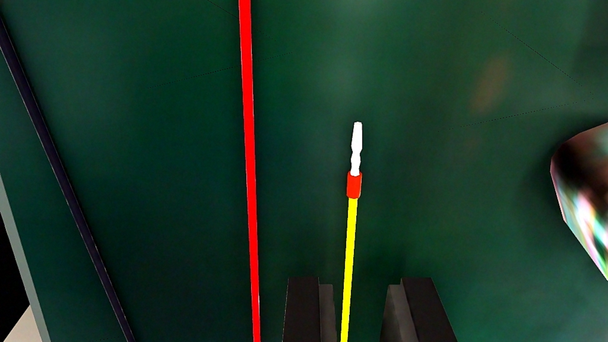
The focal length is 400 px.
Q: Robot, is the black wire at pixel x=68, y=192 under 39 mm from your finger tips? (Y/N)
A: N
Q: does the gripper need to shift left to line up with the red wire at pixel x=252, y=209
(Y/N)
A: Y
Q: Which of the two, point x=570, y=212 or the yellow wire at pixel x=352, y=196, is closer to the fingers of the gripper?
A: the yellow wire at pixel x=352, y=196
